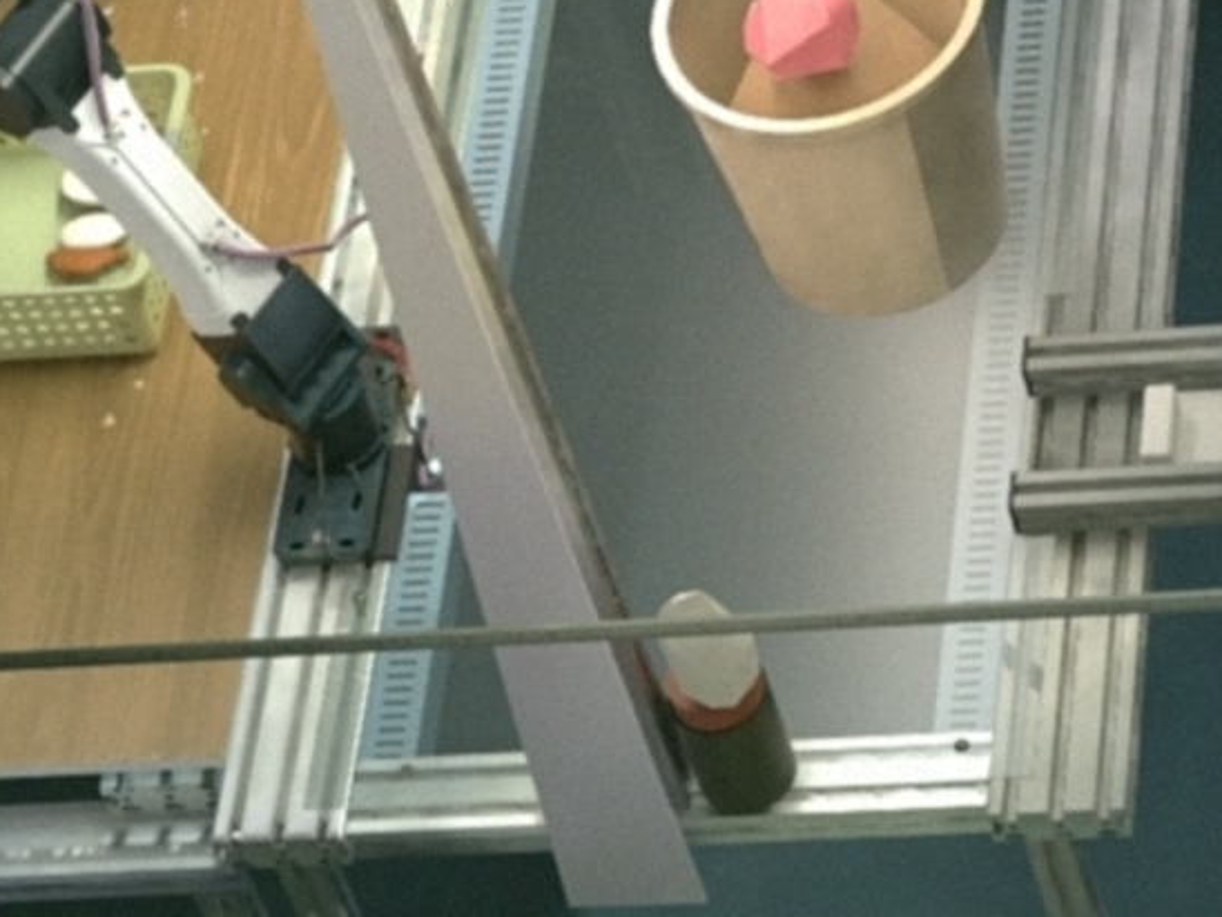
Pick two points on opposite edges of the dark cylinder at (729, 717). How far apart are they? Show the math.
True size ≈ 6.4 cm
Edge pixels: (680, 735), (775, 701)
Size in pixels = sqrt((775 - 680)^2 + (735 - 701)^2) = 101 px
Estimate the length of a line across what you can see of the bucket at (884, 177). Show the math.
True size ≈ 20.0 cm
Edge pixels: (718, 164), (985, 31)
Size in pixels = sqrt((985 - 718)^2 + (164 - 31)^2) = 298 px
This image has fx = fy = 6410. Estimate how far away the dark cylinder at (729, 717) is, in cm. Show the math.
Distance = focal length * true size / size in pixels = 6410 * 6.4 / 101 = 406.2 cm
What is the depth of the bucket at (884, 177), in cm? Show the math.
Distance = focal length * true size / size in pixels = 6410 * 20.0 / 298 = 430.2 cm
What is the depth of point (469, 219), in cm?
374.0
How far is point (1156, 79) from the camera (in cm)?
446.2
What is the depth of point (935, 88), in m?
4.194
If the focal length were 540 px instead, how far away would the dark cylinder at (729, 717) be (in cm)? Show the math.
Distance = focal length * true size / size in pixels = 540 * 6.4 / 101 = 34.2 cm
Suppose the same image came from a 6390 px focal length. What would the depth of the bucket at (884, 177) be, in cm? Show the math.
Distance = focal length * true size / size in pixels = 6390 * 20.0 / 298 = 428.9 cm
